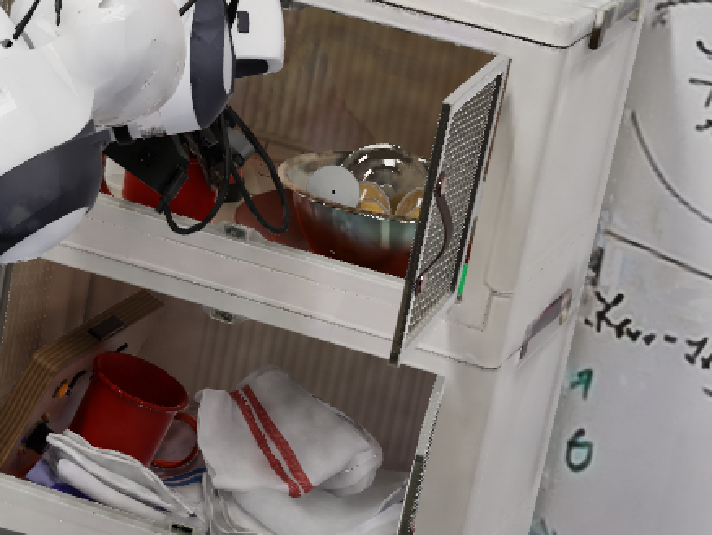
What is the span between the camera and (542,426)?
271.1cm

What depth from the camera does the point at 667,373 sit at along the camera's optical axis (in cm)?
272.7

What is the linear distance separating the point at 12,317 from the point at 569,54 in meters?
0.61

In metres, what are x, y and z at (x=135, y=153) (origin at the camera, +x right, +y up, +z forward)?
(-0.170, 0.088, 2.377)

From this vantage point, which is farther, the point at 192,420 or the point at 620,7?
the point at 192,420

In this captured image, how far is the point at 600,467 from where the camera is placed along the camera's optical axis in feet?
9.09

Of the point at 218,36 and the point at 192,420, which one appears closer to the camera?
the point at 218,36

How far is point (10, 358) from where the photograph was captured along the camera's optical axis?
2738 mm

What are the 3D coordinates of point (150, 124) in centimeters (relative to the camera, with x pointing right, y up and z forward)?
(-15.2, 10.5, 226.5)

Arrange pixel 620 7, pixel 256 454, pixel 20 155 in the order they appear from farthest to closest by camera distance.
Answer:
pixel 256 454 → pixel 620 7 → pixel 20 155

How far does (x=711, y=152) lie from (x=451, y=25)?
379 mm

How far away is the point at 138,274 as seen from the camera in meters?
2.52

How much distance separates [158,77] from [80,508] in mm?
698

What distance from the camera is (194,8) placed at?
2.27 m

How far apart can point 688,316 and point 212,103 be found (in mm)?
619

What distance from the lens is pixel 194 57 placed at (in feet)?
7.37

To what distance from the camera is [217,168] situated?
8.228ft

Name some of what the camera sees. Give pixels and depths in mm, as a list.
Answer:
- red striped white towel (277, 423): 2665 mm
